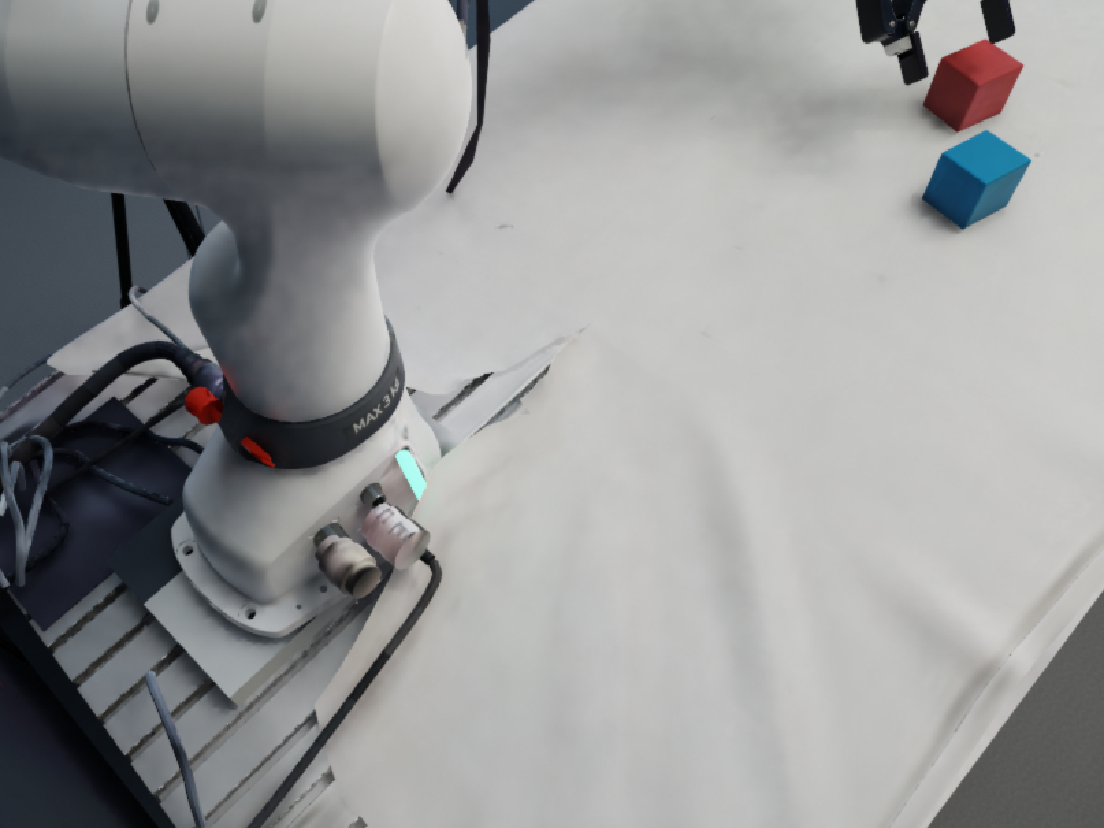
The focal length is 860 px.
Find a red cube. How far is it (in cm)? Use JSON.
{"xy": [959, 89], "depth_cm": 78.9}
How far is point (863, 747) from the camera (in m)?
0.562
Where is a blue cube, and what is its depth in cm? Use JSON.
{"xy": [981, 173], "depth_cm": 71.9}
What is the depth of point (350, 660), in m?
0.628
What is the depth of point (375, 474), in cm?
59.0
